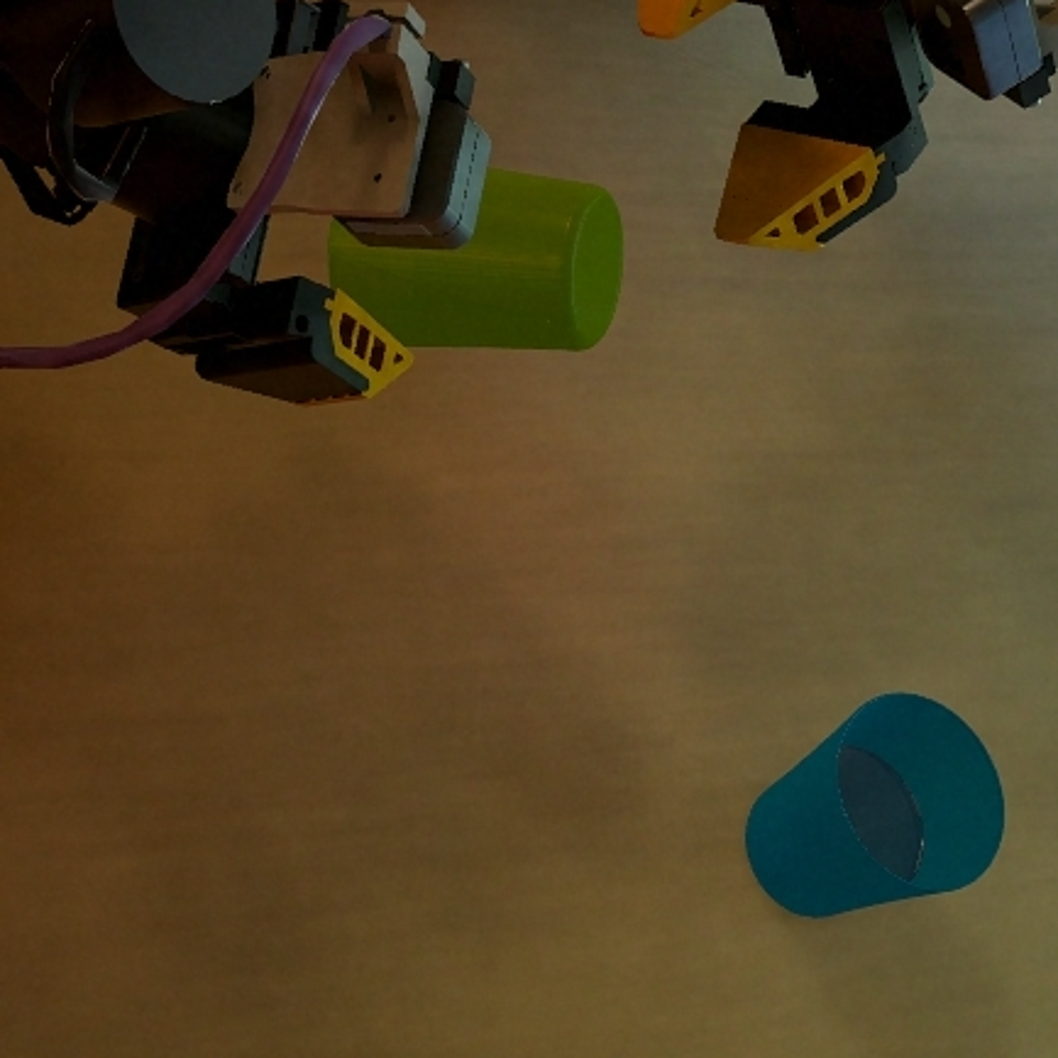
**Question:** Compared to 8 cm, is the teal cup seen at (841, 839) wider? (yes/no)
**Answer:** Yes.

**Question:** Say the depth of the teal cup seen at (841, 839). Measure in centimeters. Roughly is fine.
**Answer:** 105 cm.

